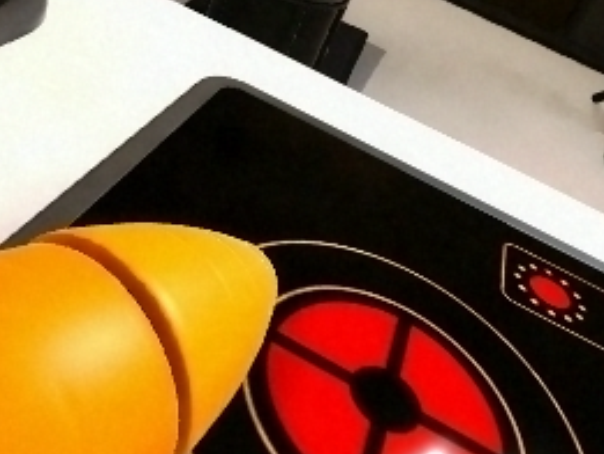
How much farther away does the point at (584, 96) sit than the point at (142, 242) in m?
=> I'd say 0.743 meters.
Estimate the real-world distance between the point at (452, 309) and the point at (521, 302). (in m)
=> About 0.025 meters.
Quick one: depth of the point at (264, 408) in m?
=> It's about 0.111 meters away.
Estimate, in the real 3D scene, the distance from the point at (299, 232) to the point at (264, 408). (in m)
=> Just about 0.056 meters.
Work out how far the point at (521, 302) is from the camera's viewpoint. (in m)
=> About 0.173 meters from the camera.
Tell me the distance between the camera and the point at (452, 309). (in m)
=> Close to 0.158 meters.
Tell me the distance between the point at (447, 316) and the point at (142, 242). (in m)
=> Around 0.097 meters.
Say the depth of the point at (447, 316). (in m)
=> Depth: 0.155 meters.
